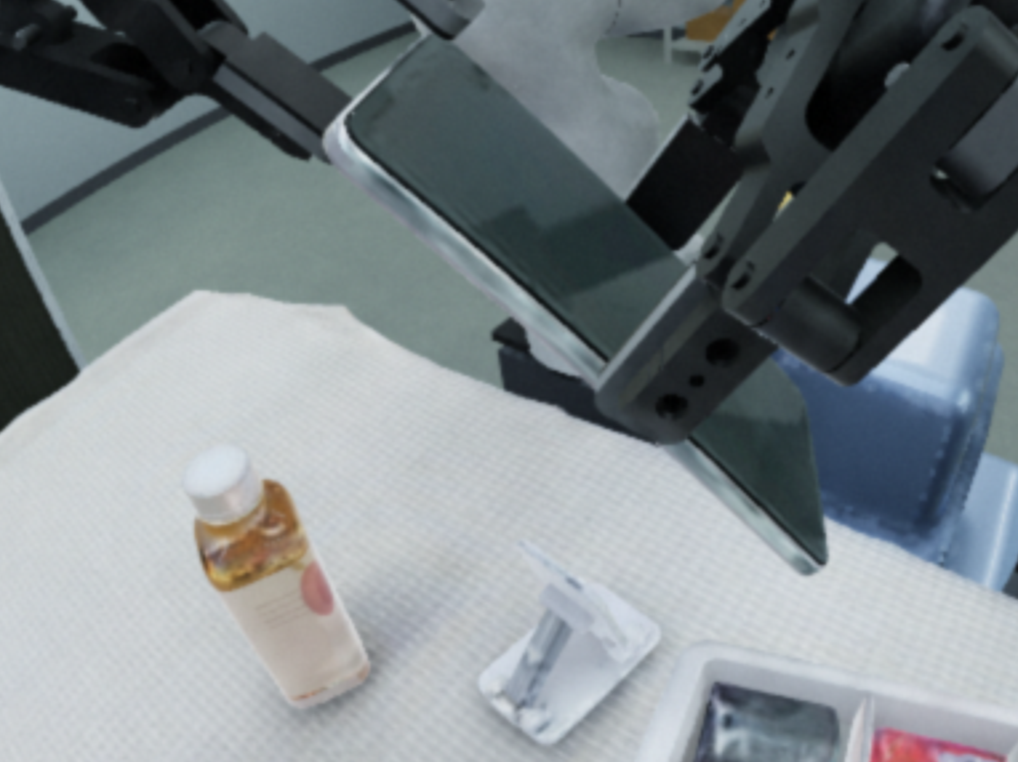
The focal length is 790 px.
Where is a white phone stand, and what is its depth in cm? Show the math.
Location: (587, 656)
Edges: (502, 714), (594, 583)
Span in pixels = sqrt((594 - 502)**2 + (714 - 583)**2) = 160 px
Real span ~ 10.1 cm
Distance = focal length * real span / span in pixels = 790 * 10.1 / 160 = 49.9 cm
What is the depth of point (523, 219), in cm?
16.2
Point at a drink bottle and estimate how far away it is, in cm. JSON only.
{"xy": [254, 560], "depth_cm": 38.3}
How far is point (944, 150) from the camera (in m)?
0.087
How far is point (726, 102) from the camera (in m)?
0.186
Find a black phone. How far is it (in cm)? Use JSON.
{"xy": [481, 147], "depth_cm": 16.3}
